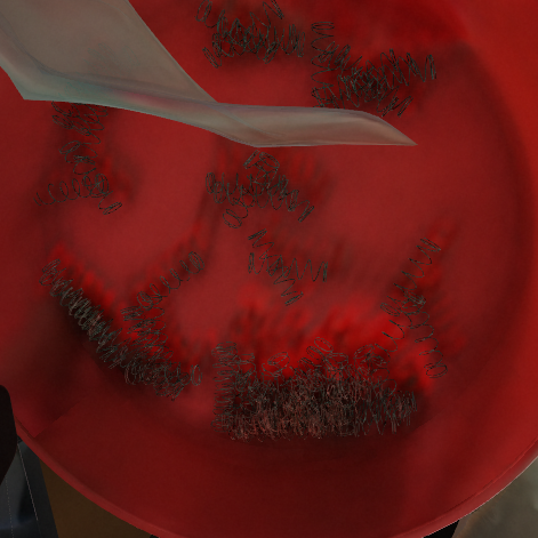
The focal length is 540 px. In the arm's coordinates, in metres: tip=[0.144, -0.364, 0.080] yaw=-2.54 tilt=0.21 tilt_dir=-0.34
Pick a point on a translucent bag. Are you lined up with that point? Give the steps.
Translucent bag: pixel (95, 42)
Spot straight below the gripper: (361, 281)
Offset right in the picture ≈ -0.058 m
Offset up in the picture ≈ 0.065 m
Picture right, in the arm's axes = (cos(yaw), sin(yaw)) = (cos(-2.54), sin(-2.54)) = (-0.824, -0.566)
Picture up, in the arm's axes = (-sin(yaw), cos(yaw)) = (0.566, -0.824)
Move = offset right × picture right + offset up × picture up = -0.058 × (-0.824, -0.566) + 0.065 × (0.566, -0.824) = (0.085, -0.021) m
Goal = tip + move = (0.144, -0.364) + (0.085, -0.021) = (0.229, -0.385) m
Distance to move = √(0.085² + (-0.021)²) = 0.088 m
Lined up (within 0.02 m)? 0.088 ≥ 0.02, so no
